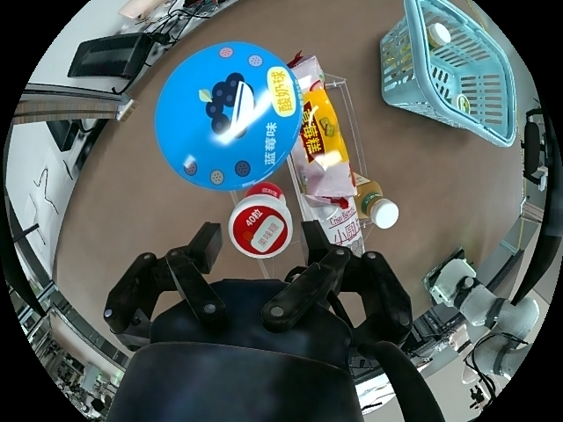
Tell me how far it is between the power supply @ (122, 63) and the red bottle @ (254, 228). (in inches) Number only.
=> 18.8
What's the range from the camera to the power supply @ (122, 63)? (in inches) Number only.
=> 9.5
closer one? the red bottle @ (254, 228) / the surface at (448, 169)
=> red bottle @ (254, 228)
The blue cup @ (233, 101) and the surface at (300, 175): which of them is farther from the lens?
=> surface at (300, 175)
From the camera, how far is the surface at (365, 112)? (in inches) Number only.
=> 13.5
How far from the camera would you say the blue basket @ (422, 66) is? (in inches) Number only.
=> 6.1
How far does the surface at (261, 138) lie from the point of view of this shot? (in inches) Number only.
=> 4.2
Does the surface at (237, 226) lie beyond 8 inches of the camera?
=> No.
